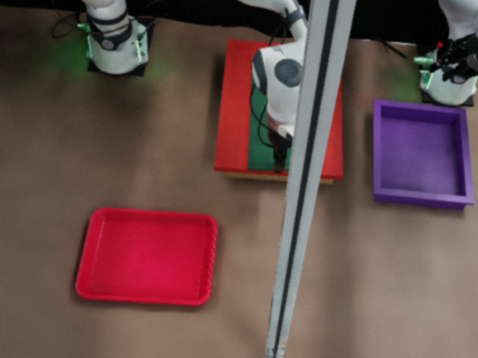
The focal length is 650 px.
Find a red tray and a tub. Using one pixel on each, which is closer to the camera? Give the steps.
Red tray: at (115, 249), depth ≈ 172.3 cm
Tub: at (421, 144), depth ≈ 201.4 cm
Compare the depths: 172.3 < 201.4
Closer to the camera: red tray
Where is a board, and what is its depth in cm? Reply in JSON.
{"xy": [240, 53], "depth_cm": 202.6}
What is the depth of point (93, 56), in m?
1.999
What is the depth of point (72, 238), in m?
1.729
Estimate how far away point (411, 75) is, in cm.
216.2
